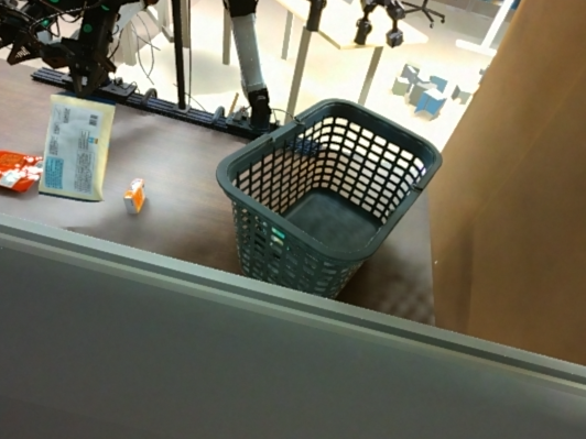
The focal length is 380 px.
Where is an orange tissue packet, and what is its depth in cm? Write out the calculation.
Pixel: (137, 190)
Opposite edges: (127, 211), (143, 180)
Span in the image = √((143 − 127)² + (211 − 180)²) = 35 px
Actual span ≈ 8.1 cm
Distance = focal length × actual span ÷ span in the image = 380 × 8.1 ÷ 35 = 87.9 cm
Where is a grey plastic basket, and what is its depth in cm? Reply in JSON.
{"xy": [327, 226], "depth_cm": 94.5}
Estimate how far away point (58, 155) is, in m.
0.777
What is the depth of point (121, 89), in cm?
113.7
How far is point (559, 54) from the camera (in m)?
0.651
